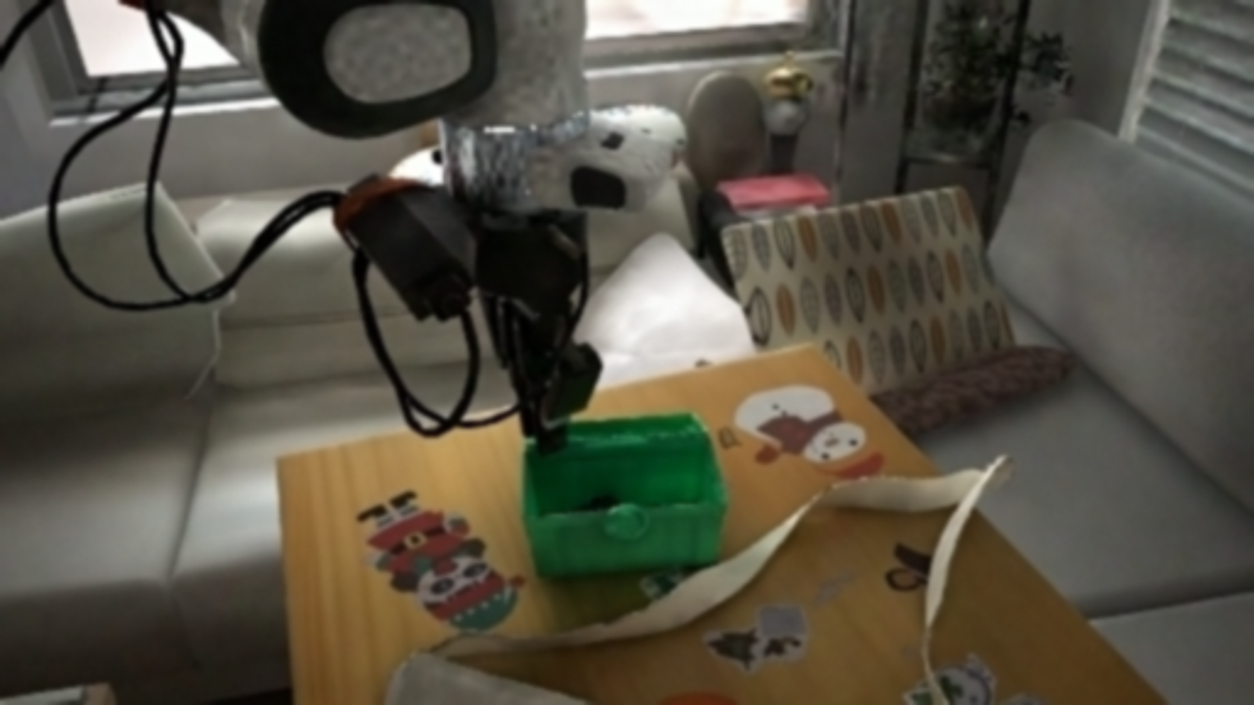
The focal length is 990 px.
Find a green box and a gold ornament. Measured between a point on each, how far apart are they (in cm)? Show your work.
Green box: at (684, 495), depth: about 75.4 cm
Gold ornament: at (784, 91), depth: about 227.6 cm
Offset across the image: about 77.5 cm
Depth offset = 227.6 - 75.4 = 152.2 cm
Straight-line distance = sqrt(offset across the image^2 + depth offset^2) = sqrt(77.5^2 + 152.2^2) = 170.8 cm
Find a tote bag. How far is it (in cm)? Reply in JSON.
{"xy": [677, 610], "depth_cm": 65.2}
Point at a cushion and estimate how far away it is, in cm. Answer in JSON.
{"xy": [1029, 363], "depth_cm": 176.7}
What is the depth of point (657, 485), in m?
0.747
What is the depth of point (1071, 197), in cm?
186.5
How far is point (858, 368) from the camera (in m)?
1.714
